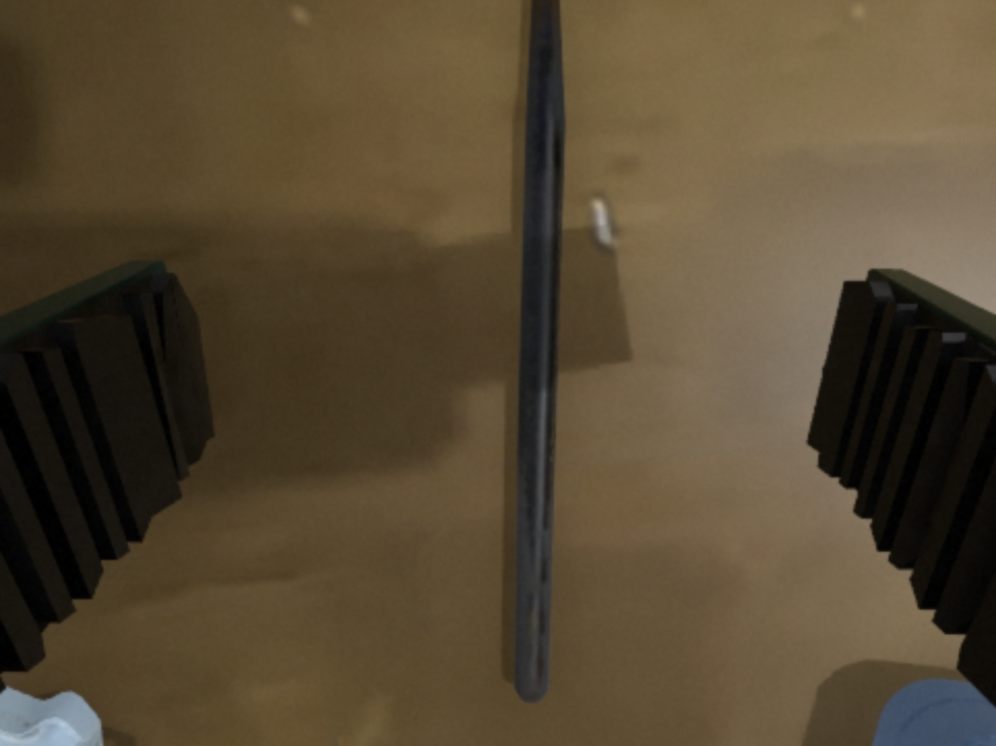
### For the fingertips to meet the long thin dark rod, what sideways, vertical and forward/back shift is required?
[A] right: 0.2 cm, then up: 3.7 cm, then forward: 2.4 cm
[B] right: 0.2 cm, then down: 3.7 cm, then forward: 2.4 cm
B

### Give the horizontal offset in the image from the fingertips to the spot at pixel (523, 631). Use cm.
right: 0.1 cm

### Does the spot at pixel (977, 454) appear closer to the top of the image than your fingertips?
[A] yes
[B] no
B

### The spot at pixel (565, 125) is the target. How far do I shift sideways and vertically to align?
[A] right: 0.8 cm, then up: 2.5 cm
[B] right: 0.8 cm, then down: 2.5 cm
A

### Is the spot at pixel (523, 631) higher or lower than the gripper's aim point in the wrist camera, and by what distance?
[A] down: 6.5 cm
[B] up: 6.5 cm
A

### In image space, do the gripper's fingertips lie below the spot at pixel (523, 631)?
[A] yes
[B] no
B

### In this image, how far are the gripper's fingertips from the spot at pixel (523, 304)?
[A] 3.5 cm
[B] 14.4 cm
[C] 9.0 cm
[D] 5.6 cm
A

